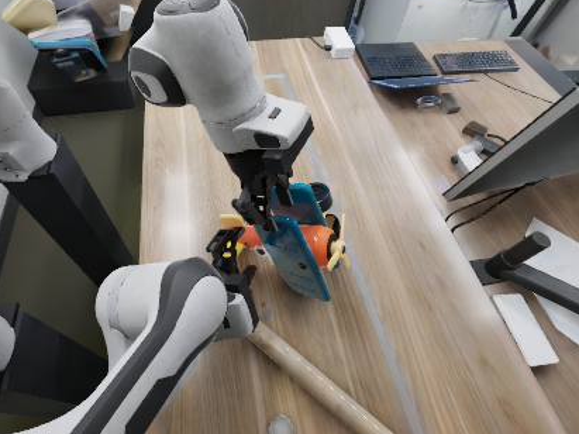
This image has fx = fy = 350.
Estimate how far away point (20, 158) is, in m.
0.864
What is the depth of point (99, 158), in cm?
207.4
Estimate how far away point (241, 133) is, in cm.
40.5
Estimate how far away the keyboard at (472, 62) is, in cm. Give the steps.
Physical size: about 29.9 cm
Endpoints: (436, 65), (514, 60)
Size in pixels = sqrt((514 - 436)^2 + (65 - 60)^2) = 78 px
Depth = focal length * physical size / size in pixels = 350 * 29.9 / 78 = 134.2 cm
